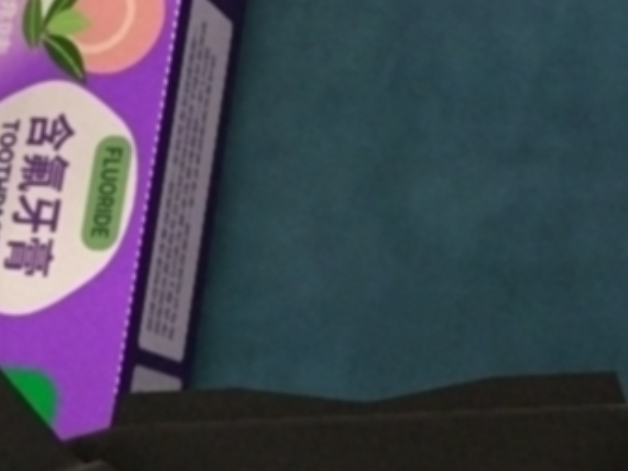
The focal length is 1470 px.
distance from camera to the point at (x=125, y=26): 34.8 centimeters.
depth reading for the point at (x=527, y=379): 9.2 centimeters.
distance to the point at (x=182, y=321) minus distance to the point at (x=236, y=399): 26.6 centimeters.
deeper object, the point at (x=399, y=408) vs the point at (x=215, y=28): The point at (x=215, y=28).
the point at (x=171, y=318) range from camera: 35.1 centimeters.
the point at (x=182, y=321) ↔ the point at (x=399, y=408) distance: 27.0 centimeters.
